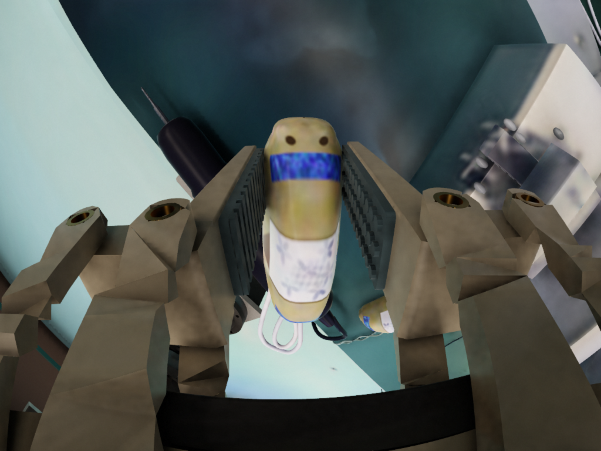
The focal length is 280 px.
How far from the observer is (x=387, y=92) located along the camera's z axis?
165 millimetres

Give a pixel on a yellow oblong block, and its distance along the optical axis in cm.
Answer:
(307,242), 8.5 cm

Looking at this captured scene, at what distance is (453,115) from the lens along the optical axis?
15.8 centimetres

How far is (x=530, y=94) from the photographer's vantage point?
87mm

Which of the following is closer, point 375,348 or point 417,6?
point 417,6

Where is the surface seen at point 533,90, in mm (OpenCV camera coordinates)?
(104, -61, 86)

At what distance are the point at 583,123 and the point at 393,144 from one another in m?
0.125

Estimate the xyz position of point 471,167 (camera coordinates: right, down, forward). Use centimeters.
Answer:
(8.7, -2.9, 12.3)

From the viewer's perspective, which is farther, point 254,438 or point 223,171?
point 223,171

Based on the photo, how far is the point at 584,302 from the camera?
2.99 inches

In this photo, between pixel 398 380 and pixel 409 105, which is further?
pixel 409 105

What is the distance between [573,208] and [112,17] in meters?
0.341

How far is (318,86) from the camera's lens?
173 mm

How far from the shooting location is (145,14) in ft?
0.528

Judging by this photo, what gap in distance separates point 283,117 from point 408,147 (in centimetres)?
9.1

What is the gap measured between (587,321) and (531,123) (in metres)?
0.090

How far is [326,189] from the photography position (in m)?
0.084

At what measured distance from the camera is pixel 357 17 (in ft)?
0.464
